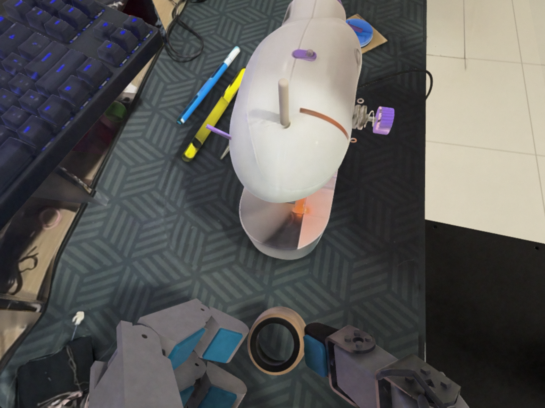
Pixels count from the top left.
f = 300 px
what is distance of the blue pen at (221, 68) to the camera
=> 0.437 m
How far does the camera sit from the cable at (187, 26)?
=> 0.483 m
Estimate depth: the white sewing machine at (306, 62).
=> 0.194 m
